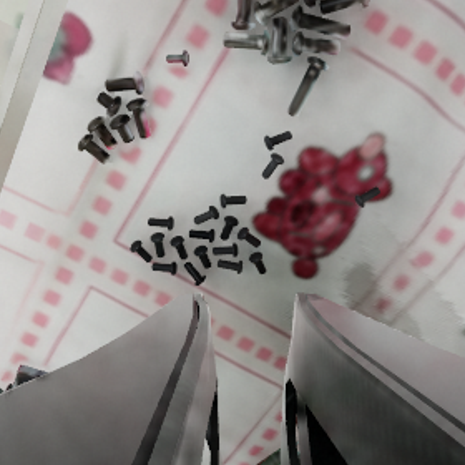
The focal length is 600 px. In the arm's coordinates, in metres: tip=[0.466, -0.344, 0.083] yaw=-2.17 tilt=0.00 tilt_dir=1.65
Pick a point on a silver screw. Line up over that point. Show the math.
Silver screw: pixel (233, 39)
Going straight down, the gripper lands at: (227, 179)
Gap right in the image ~ 0.001 m
Gap up in the image ~ 0.031 m
Image right, in the arm's axes = (cos(yaw), sin(yaw)) = (cos(-2.17), sin(-2.17)) = (-0.564, -0.826)
Image up, in the arm's axes = (-sin(yaw), cos(yaw)) = (0.826, -0.564)
Move = gap right * image right + gap up * image up = 0.001 * (-0.564, -0.826) + 0.031 * (0.826, -0.564) = (0.025, -0.018) m
Goal = tip + move = (0.466, -0.344) + (0.025, -0.018) = (0.491, -0.362) m
Distance to move = sqrt(0.025**2 + (-0.018)**2) = 0.031 m
Lined up before moving (within 0.02 m)? 0.031 >= 0.02, so no
